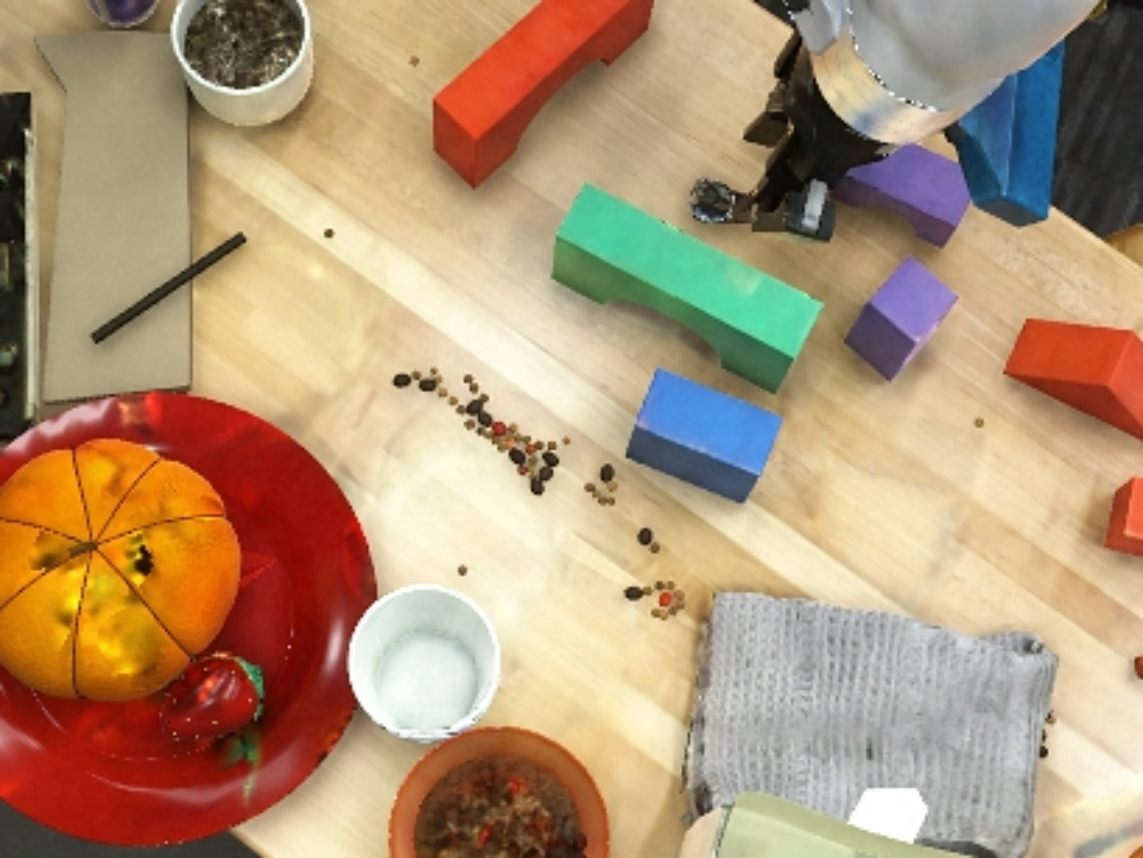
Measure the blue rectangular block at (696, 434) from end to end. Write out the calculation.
Physical size ≈ 7.4 cm
Edges: (640, 412), (765, 462)
Apparent size = √((765 − 640)² + (462 − 412)²) = 135 px
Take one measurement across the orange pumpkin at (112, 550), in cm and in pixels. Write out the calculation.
Physical size ≈ 13.8 cm
Edges: (42, 692), (159, 458)
Apparent size = √((159 − 42)² + (692 − 458)²) = 262 px
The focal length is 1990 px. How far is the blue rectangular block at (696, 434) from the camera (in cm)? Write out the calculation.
Distance from the camera = focal length × physical size / apparent size = 1990 × 7.4 / 135 = 109.1 cm
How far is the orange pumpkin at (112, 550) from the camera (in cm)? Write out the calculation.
Distance from the camera = focal length × physical size / apparent size = 1990 × 13.8 / 262 = 104.8 cm
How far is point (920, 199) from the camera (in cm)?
116.5
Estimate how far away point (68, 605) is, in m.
1.026
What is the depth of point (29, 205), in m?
1.173
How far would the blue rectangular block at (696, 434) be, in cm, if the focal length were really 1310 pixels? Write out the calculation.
Distance from the camera = focal length × physical size / apparent size = 1310 × 7.4 / 135 = 71.8 cm
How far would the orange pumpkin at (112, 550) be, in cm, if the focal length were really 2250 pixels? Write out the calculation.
Distance from the camera = focal length × physical size / apparent size = 2250 × 13.8 / 262 = 118.5 cm
